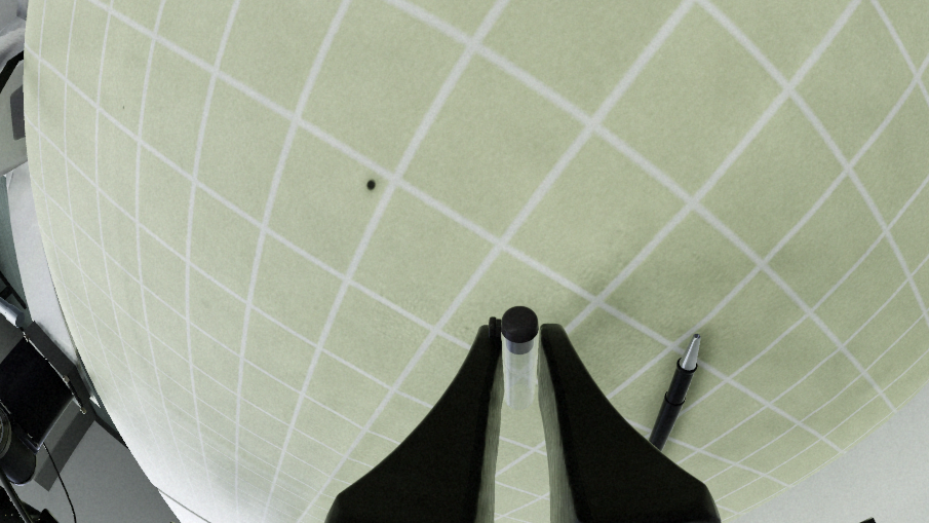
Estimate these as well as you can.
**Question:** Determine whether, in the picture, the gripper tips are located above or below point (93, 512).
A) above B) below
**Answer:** A

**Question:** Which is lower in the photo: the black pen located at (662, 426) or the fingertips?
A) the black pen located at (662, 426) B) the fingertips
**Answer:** A

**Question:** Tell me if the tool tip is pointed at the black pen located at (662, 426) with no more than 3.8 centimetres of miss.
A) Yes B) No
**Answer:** B

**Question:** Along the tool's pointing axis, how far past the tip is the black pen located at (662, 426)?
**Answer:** 1.8 centimetres

